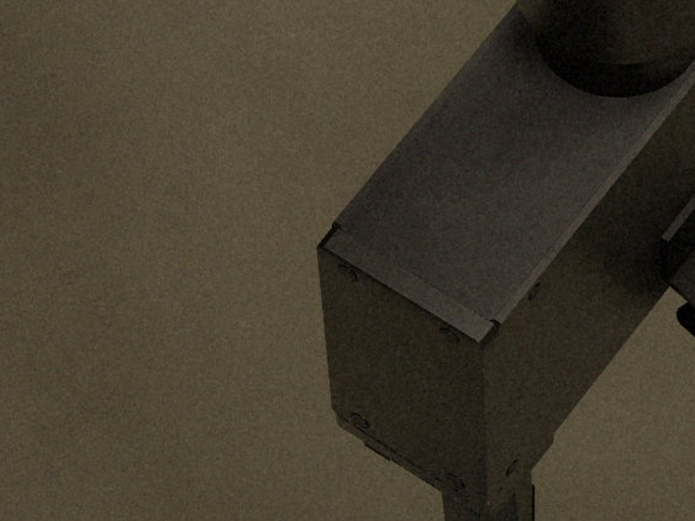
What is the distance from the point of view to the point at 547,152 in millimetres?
867

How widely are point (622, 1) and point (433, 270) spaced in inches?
2.79

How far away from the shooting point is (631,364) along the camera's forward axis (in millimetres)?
1152

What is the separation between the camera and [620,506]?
1.131m

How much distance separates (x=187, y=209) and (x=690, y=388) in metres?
0.158

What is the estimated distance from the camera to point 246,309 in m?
1.169

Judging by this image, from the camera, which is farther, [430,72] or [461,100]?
[430,72]

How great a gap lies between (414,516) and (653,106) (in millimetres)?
286

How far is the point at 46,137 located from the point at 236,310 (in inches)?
3.29

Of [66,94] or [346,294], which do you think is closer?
[346,294]

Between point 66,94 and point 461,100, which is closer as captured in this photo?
point 461,100

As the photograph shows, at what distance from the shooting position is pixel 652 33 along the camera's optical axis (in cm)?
84.4

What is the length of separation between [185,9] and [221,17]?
12 millimetres

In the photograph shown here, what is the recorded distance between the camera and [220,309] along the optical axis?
116.9 centimetres

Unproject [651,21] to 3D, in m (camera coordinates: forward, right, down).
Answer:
(0.840, 0.063, -0.050)

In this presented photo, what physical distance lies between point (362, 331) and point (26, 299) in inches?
12.32

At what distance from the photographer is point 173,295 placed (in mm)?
1173

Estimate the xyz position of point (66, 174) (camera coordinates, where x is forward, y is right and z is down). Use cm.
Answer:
(119.5, -8.4, -2.5)

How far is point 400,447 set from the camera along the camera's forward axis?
0.915 m

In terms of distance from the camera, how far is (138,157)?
1196 millimetres

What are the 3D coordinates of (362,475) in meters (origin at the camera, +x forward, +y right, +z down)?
(1.141, 0.004, 0.061)
